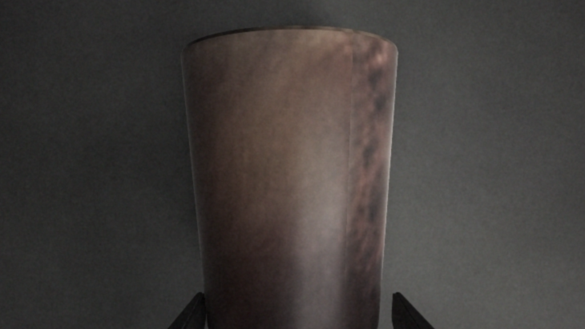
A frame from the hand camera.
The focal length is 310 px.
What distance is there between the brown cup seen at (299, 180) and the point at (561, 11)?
18.1 cm.
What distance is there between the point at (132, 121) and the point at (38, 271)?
9.6 cm.
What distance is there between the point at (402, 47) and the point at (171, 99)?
12.4 cm.
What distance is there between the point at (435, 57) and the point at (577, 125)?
8.6 cm.
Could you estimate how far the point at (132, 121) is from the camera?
16.2 cm.
